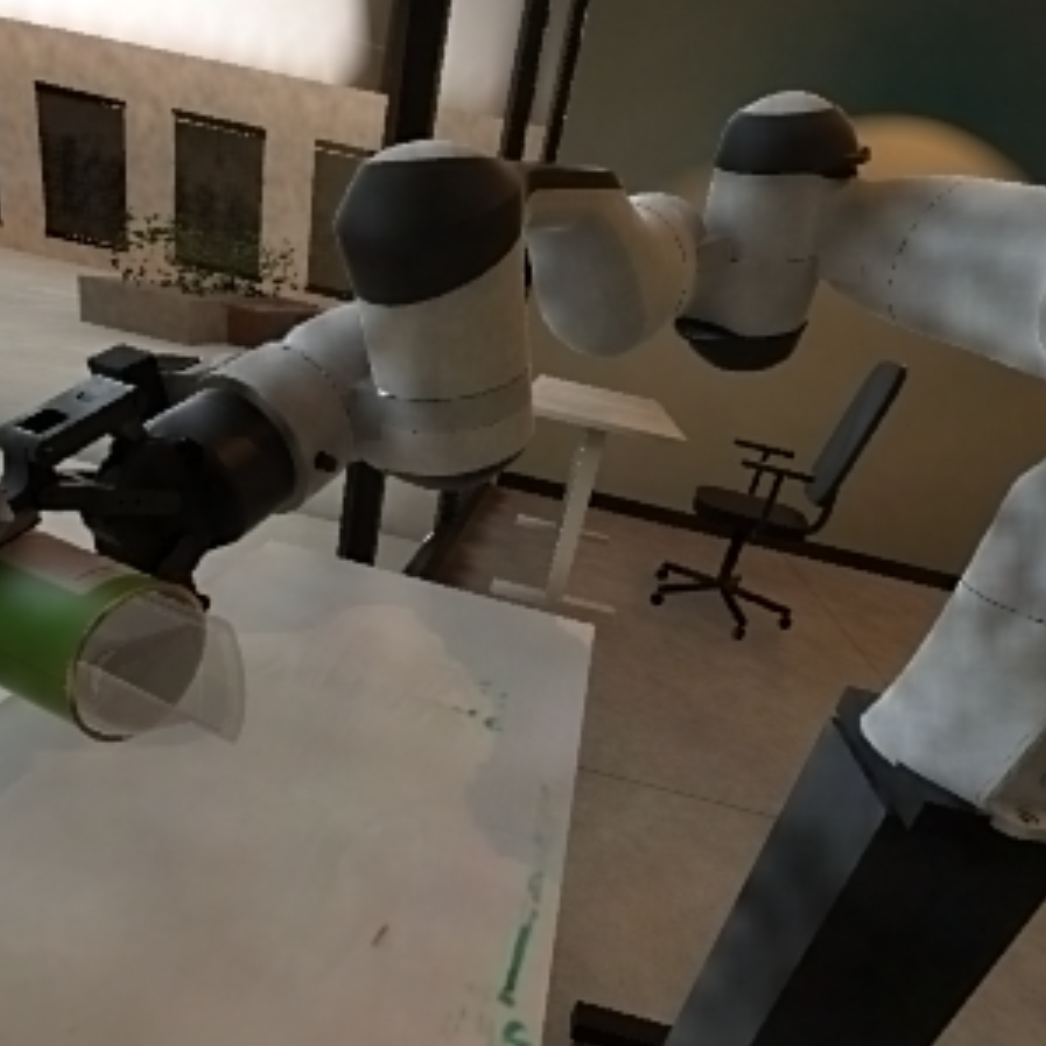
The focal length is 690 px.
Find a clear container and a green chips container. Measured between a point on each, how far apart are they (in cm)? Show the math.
Clear container: pixel (201, 676), depth ≈ 28.1 cm
Green chips container: pixel (8, 596), depth ≈ 26.2 cm
Gap across the image ≈ 7.3 cm
Depth gap = 28.1 - 26.2 = 1.9 cm
Straight-line distance = √(gap across the image² + depth gap²) = √(7.3² + 1.9²) = 7.5 cm
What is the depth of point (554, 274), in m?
0.513
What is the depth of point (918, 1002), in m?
0.586
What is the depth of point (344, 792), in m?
0.460
